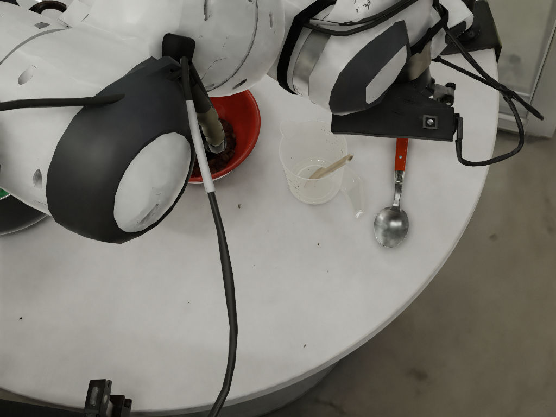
Distance of the red-handled spoon at <389, 225> from the lens, in cm?
I'd estimate 116.1 cm.
Determine the distance from the surface at <56, 101> to the red-handled spoon at <389, 225>. Answer in cm.
Best guess: 70.3 cm.
Need depth of the small wooden spoon at <345, 160> from the camera. Answer in cm.
Approximately 107.5 cm.
Camera-to-surface at <57, 339> range, in cm?
I'd say 112.5 cm.
